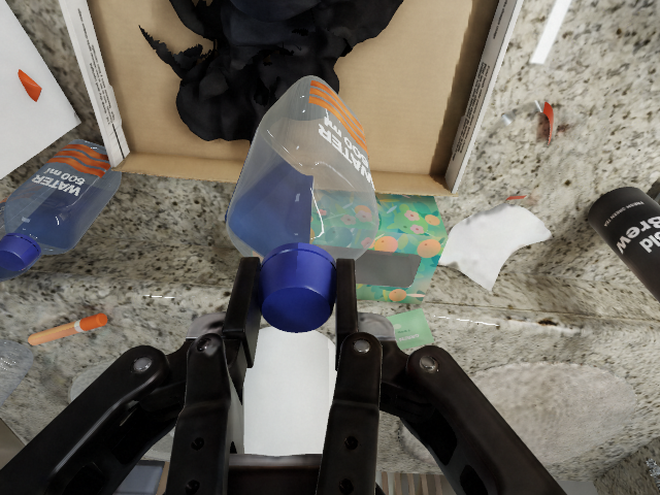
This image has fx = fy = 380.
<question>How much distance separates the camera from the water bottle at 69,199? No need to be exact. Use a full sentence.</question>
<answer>The z-distance from the camera to the water bottle at 69,199 is 38 cm.</answer>
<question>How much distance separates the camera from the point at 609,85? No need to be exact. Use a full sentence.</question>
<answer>The z-distance from the camera to the point at 609,85 is 41 cm.</answer>
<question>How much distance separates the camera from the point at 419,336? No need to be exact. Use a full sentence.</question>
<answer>The z-distance from the camera to the point at 419,336 is 50 cm.</answer>
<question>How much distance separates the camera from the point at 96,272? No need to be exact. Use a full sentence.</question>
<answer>The z-distance from the camera to the point at 96,272 is 49 cm.</answer>
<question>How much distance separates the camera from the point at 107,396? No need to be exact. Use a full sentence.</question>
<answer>The z-distance from the camera to the point at 107,396 is 10 cm.</answer>
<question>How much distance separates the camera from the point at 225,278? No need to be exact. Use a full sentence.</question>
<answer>The z-distance from the camera to the point at 225,278 is 51 cm.</answer>
